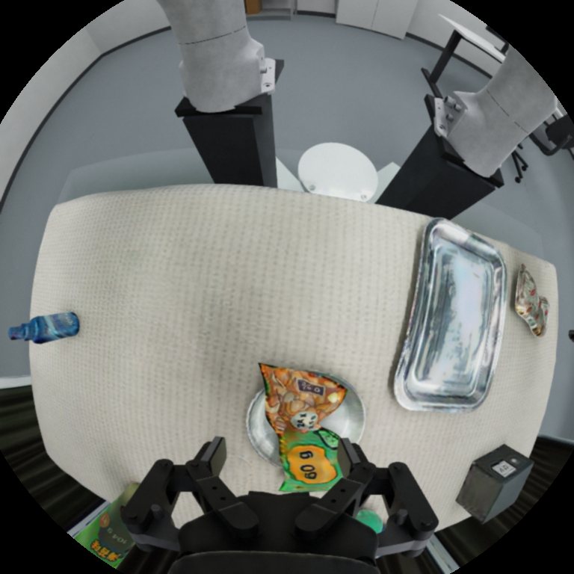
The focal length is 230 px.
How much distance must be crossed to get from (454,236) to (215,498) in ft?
1.275

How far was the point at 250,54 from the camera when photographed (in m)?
0.217

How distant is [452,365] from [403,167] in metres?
0.515

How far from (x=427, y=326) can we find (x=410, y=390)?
88 mm

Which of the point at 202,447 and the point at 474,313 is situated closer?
the point at 202,447

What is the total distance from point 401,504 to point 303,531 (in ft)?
0.167

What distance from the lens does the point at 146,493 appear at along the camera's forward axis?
6.2cm

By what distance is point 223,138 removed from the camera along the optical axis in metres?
0.372

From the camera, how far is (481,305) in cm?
26.3

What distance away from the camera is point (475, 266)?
10.68 inches

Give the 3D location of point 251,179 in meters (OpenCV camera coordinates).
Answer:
(-0.088, -0.267, 0.515)

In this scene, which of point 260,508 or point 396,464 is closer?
point 260,508

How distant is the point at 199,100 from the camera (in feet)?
0.911

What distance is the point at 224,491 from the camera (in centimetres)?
7.4

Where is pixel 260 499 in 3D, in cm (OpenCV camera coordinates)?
(-1.3, 10.3, 7.6)

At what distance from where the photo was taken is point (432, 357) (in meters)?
0.254

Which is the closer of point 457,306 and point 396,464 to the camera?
point 396,464
